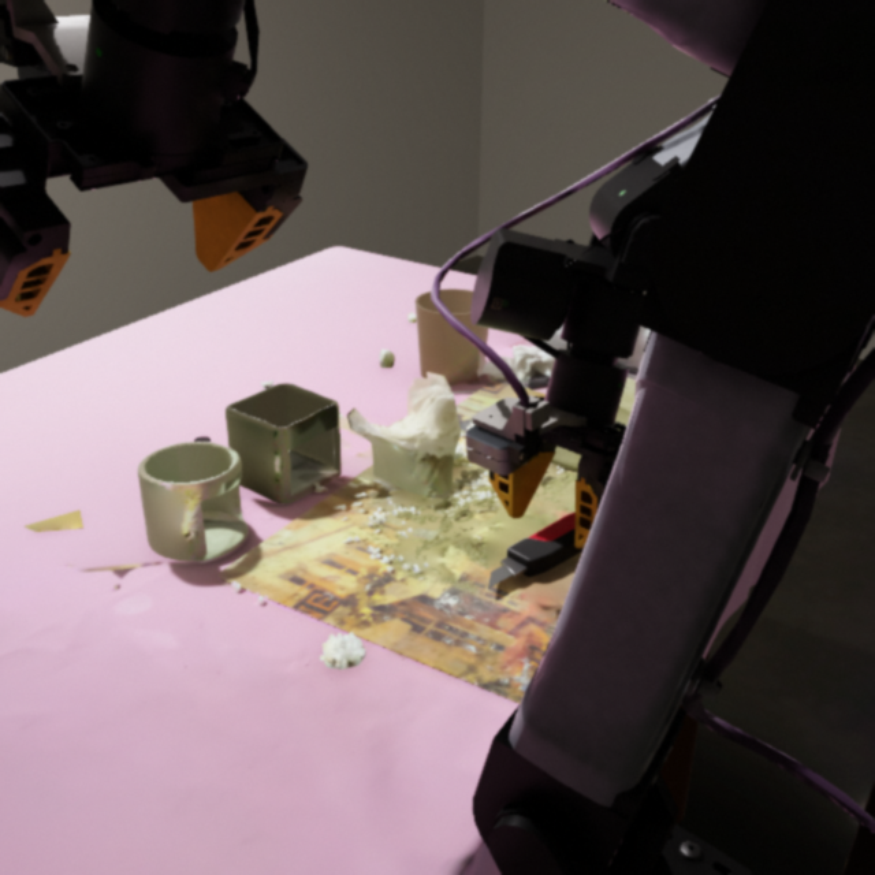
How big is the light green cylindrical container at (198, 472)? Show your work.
True size ~ 10.1 cm
Opposite edges: (187, 441), (198, 560)
Apparent size = sqrt((198 - 187)**2 + (560 - 441)**2) = 120 px
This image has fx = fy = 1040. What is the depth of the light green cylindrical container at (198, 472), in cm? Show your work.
Distance = focal length * true size / apparent size = 1040 * 10.1 / 120 = 87.5 cm
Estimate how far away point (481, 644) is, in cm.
74.0
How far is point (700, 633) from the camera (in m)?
0.369
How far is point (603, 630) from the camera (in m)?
0.384
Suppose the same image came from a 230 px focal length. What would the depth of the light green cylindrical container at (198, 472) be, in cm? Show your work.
Distance = focal length * true size / apparent size = 230 * 10.1 / 120 = 19.4 cm
